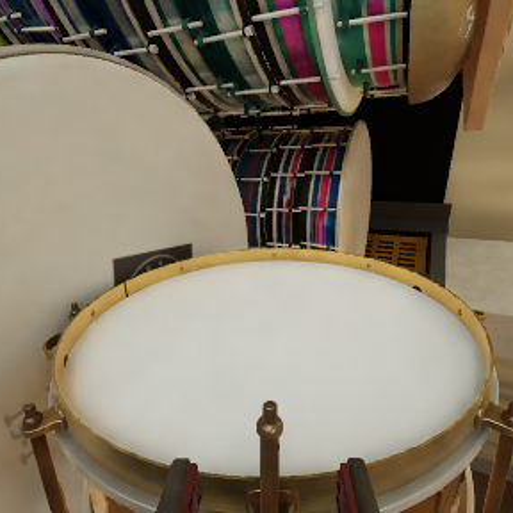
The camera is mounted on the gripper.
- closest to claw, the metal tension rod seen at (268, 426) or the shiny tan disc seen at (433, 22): The metal tension rod.
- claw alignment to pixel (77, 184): Left by 162 millimetres, up by 60 millimetres.
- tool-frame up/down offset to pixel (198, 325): Down by 48 millimetres.
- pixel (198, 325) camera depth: 271 millimetres.
